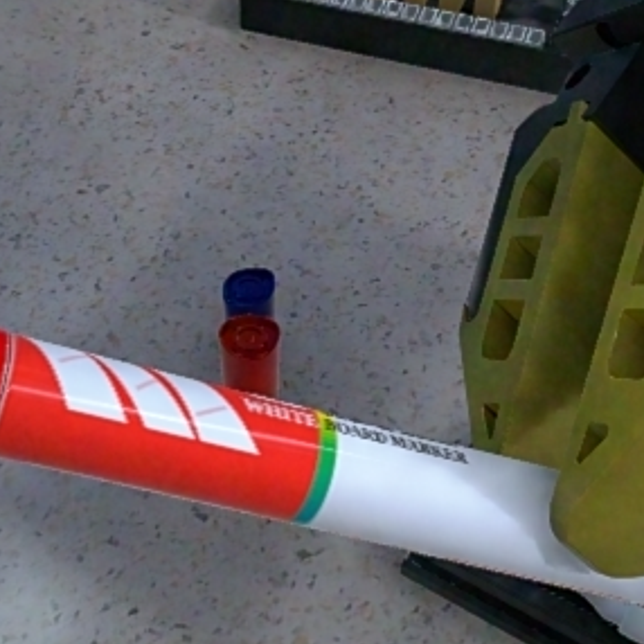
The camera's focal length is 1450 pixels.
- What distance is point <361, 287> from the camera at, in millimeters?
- 470 mm or so.
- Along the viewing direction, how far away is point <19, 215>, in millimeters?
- Around 490 mm.
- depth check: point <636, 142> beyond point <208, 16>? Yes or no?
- no
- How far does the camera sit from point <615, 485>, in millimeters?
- I'd say 190 mm.
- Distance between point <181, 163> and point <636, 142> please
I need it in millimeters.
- Close to 303 mm.
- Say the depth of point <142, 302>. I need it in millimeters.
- It's about 463 mm away.
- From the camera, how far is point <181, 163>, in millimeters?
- Around 509 mm.
